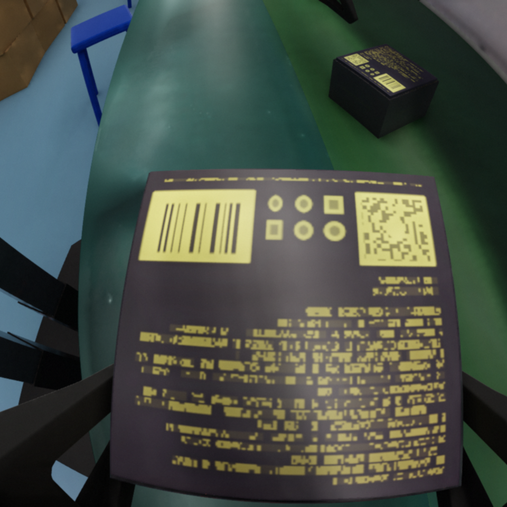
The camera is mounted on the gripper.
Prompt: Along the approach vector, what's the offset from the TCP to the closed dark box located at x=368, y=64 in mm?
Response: 325 mm.

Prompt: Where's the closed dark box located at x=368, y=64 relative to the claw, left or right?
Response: Right.

